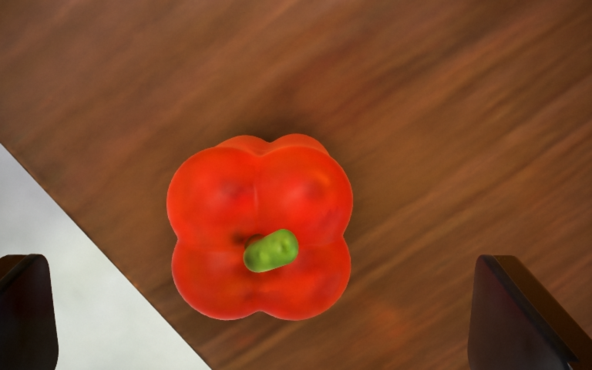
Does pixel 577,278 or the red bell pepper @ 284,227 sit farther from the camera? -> The more distant is pixel 577,278.
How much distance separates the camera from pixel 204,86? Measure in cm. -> Looks like 18.4 centimetres.
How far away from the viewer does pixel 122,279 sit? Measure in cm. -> I'd estimate 102.7 centimetres.
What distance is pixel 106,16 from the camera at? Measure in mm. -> Pixel 106,16 sits about 178 millimetres away.
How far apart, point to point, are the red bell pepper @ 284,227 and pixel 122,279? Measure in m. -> My estimate is 0.952 metres.
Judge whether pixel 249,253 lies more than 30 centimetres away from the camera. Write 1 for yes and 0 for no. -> 0
